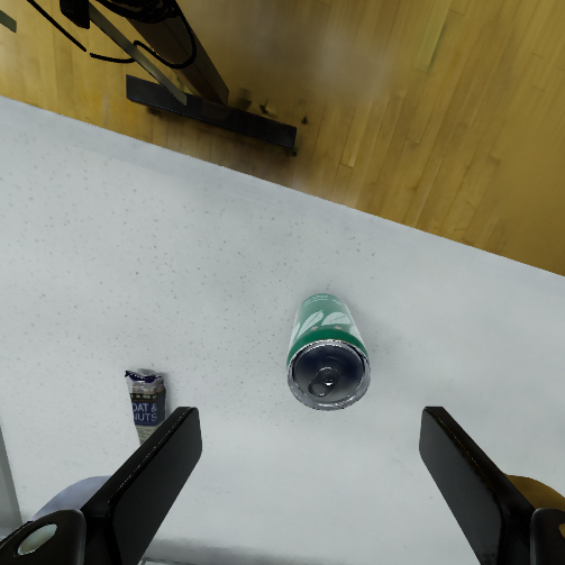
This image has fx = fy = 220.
[request] The spot at <431, 290>: offset from the fingertips, in the hand frame?
[reply] 12.3 cm right; 3.7 cm up; 14.0 cm forward
[request] Please estimate how far the soda can lies ahead of the gripper tips along its pointing axis.
[reply] around 4.3 cm
[request] Estimate the distance between the fingertips and the spot at <477, 310>.
[reply] around 22.8 cm
